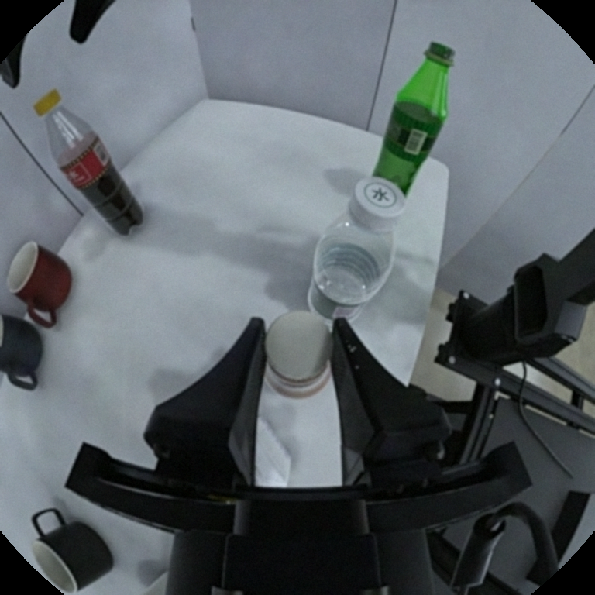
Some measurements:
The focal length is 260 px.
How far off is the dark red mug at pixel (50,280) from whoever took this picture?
0.243 metres
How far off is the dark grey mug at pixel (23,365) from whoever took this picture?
0.211 metres
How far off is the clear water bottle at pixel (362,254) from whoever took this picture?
0.156 metres
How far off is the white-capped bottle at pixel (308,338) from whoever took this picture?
0.115 metres
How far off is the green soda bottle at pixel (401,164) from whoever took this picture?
0.266 metres
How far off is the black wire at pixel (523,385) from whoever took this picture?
0.284 metres
